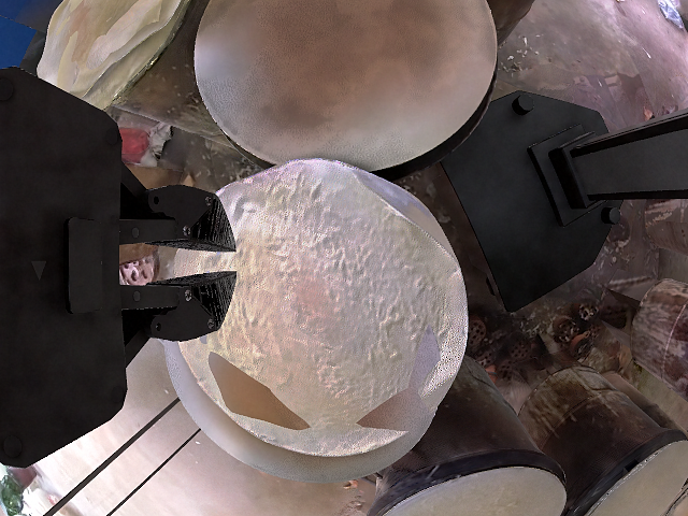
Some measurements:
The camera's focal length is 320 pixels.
How far does the crepe at 339,231 lie from the point of view of this shot? Measure in mm. Digits only.
357
Please tell me the depth of the point at 177,390 as seen from the camera. Measure in mm. Digits only.
428
Does the griddle at 417,423 fall at a range of less than 200mm from the camera?
No
Would you say the point at 317,80 sits under 150mm away from the camera?
No
What distance separates the crepe at 339,231 from the point at 645,309? Measure in mm. Digits only.
1118
how far away is the griddle at 417,423 from the point at 317,80
Measure in mm. Digits only.
449
